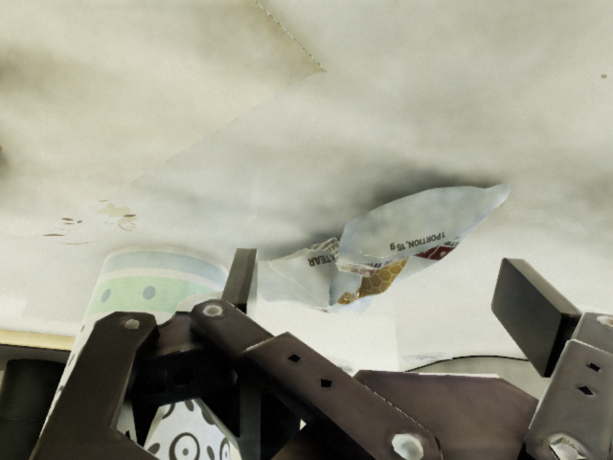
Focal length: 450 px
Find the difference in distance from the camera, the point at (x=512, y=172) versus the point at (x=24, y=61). Approximately 4.0 cm.
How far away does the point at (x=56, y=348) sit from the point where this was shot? Approximately 33.3 cm.
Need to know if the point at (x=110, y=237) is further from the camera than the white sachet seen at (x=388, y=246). Yes.
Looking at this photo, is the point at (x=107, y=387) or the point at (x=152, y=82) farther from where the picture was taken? The point at (x=152, y=82).
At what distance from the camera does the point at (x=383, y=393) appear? Approximately 9.2 cm.
